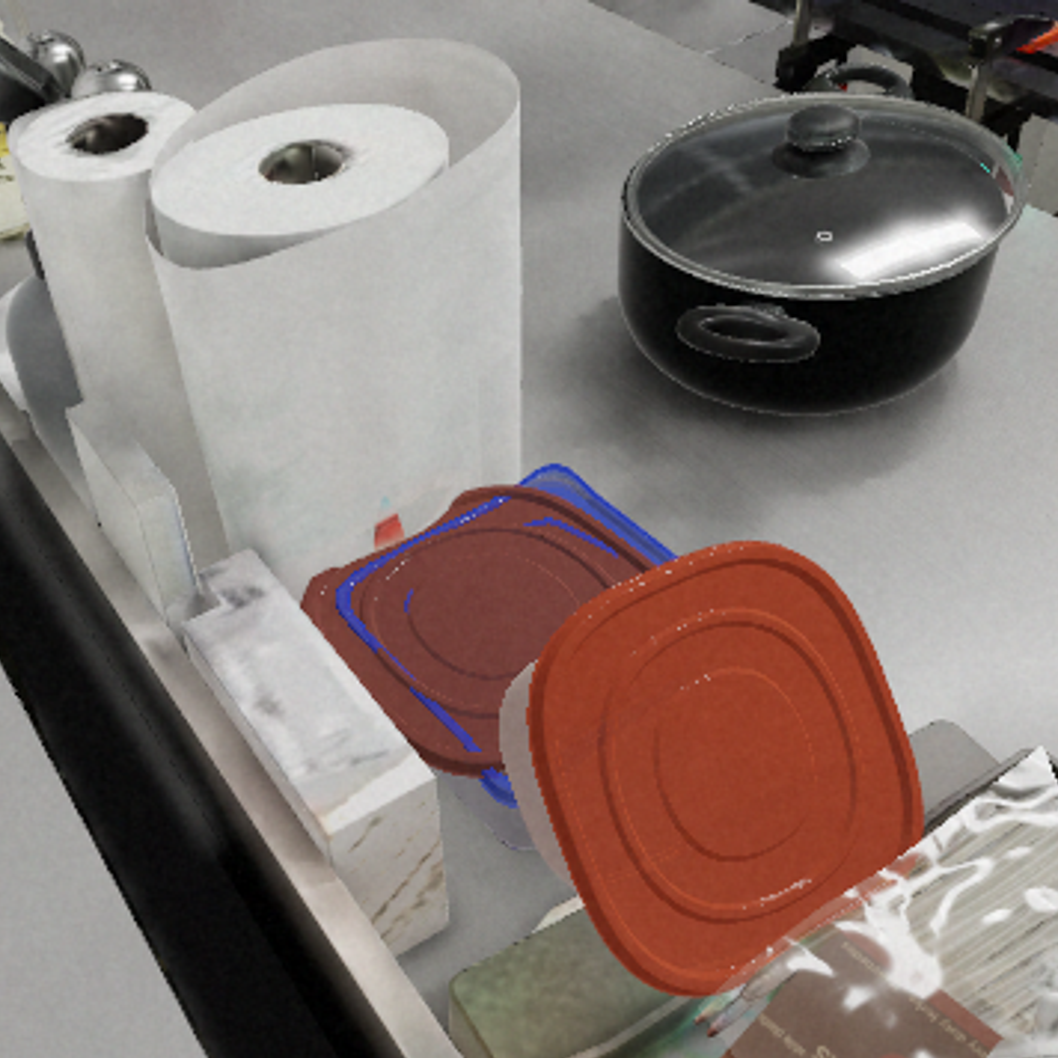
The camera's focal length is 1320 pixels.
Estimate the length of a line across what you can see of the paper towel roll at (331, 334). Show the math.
Physical size ≈ 26.3 cm
Edges: (331, 47), (331, 567)
Apparent size = 567 - 47 = 520 px
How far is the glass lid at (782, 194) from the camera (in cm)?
80.6
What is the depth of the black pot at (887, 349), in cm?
83.4
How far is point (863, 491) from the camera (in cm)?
81.7
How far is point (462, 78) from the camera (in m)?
0.666
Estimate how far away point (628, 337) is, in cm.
95.6
